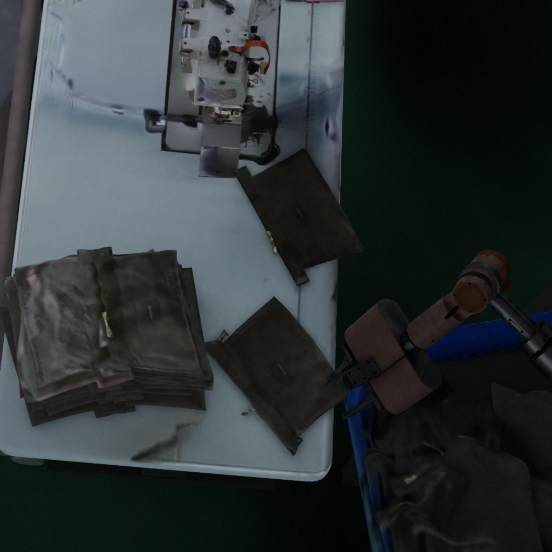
Tell me the distance from the viewpoint to the white sewing machine at (214, 68). I need it in m. -> 1.98 m.
Estimate the camera's range to the point at (130, 263). I need it in m. -> 1.96 m.
Could you tell me how far apart the brown fabric panel at (293, 367) and the sewing machine slide plate at (209, 163) really are? I need it in m. -> 0.38 m.
distance camera the point at (19, 91)
I need it in m. -> 2.26 m.
How far into the scene is the brown fabric panel at (293, 367), counting from the camera? I need it in m. -> 2.05 m.
Say whether the point at (526, 405) is located less than 4 m from the camera that shot this. -> Yes.
Would you say the sewing machine slide plate at (209, 163) lies more than 1.2 m from where the camera is? -> Yes.
